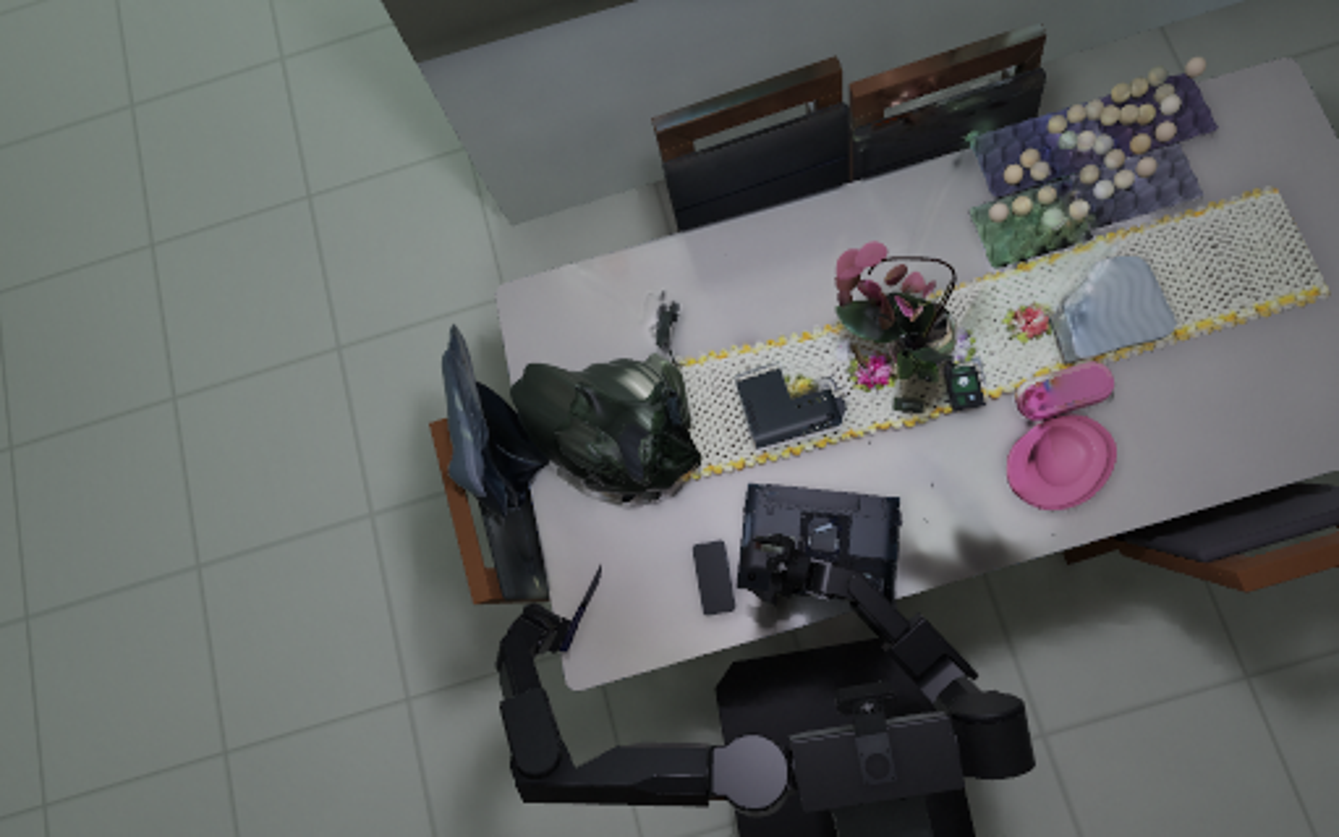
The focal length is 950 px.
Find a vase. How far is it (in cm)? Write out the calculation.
Pixel: (908, 343)
Opposite edges: (834, 311), (946, 311)
Size in the image = 946 - 834 = 112 px
Physical size: about 23.4 cm
Distance from the camera = focal length * physical size / size in the image = 950 * 23.4 / 112 = 198.5 cm
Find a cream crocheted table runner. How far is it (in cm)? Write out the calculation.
Pixel: (1238, 244)
Opposite edges: (972, 280), (1006, 391)
Size in the image = sqrt((1006 - 972)^2 + (391 - 280)^2) = 116 px
Physical size: about 28.3 cm
Distance from the camera = focal length * physical size / size in the image = 950 * 28.3 / 116 = 231.8 cm
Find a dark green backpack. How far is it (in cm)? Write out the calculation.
Pixel: (597, 440)
Opposite edges: (541, 453), (685, 392)
Size in the image = sqrt((685 - 541)^2 + (453 - 392)^2) = 156 px
Physical size: about 36.5 cm
Distance from the camera = focal length * physical size / size in the image = 950 * 36.5 / 156 = 222.3 cm
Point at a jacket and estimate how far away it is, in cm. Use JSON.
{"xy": [500, 440], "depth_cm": 226.0}
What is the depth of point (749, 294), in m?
2.331
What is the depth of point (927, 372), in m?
2.000
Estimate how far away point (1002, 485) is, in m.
2.157
